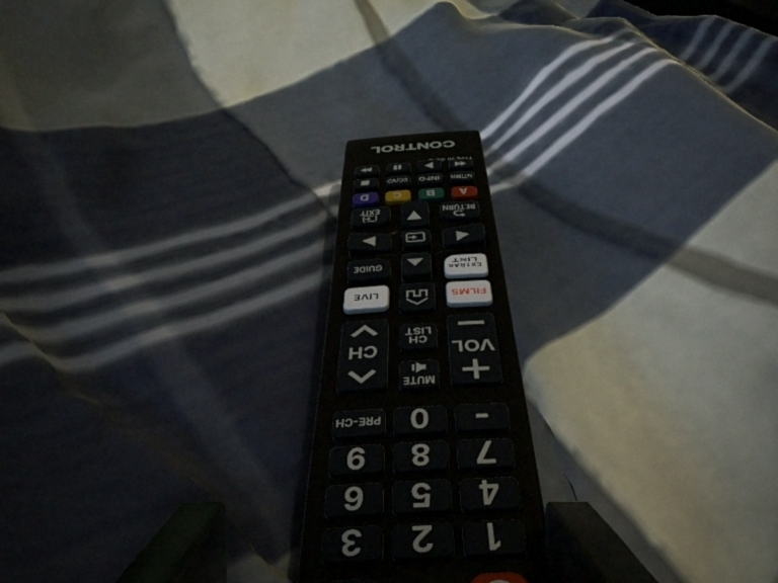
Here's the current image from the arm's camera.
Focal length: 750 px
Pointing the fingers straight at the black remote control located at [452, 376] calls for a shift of 0.5 inches to the right and 1.0 inches up.
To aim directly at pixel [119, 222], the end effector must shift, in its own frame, up.
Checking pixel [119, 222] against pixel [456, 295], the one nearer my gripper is pixel [456, 295].
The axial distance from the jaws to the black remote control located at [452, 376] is 1.0 inches.
